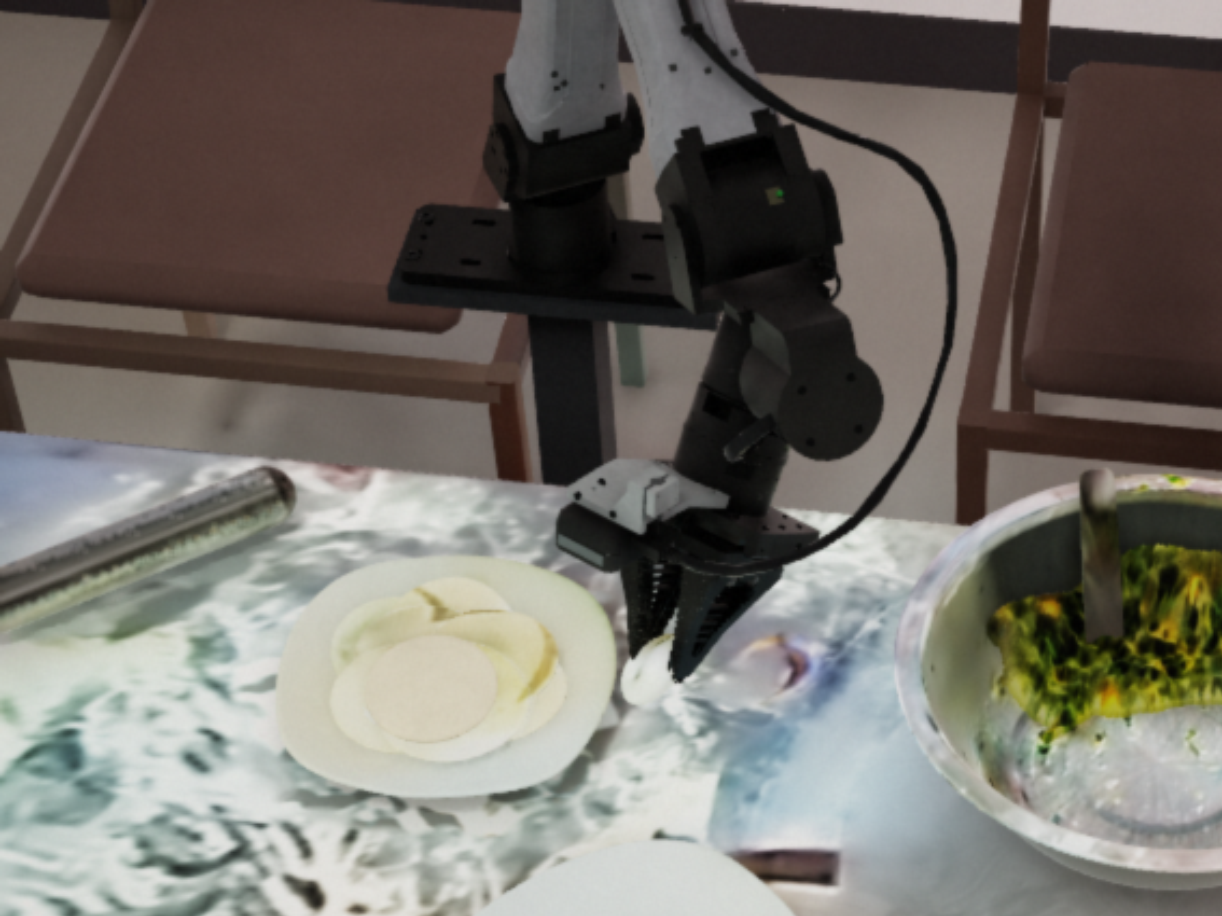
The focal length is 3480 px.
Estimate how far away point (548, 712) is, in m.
1.93
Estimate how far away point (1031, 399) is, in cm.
297.8
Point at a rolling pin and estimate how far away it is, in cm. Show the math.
Position in the image: (141, 533)
Edges: (130, 515), (153, 573)
Size in pixels = √((153 − 130)² + (573 − 515)²) = 62 px
True size ≈ 3.6 cm
Depth = focal length × true size ÷ size in pixels = 3480 × 3.6 ÷ 62 = 202.1 cm
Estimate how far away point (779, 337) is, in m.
1.73
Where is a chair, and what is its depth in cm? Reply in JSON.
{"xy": [1201, 322], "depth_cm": 244.8}
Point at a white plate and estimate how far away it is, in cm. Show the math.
Position in the image: (311, 671)
Edges: (278, 676), (615, 676)
Size in pixels = 615 − 278 = 337 px
True size ≈ 18.8 cm
Depth = focal length × true size ÷ size in pixels = 3480 × 18.8 ÷ 337 = 194.1 cm
